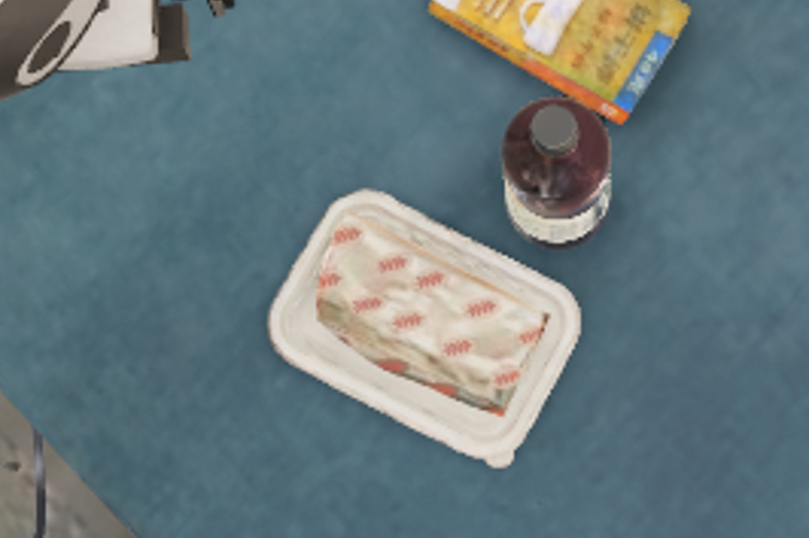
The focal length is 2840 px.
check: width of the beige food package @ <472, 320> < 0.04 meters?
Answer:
no
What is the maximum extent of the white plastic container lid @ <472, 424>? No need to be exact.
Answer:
0.2 meters
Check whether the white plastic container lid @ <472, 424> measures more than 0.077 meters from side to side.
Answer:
yes
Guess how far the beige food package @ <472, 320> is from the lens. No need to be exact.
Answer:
1.8 meters
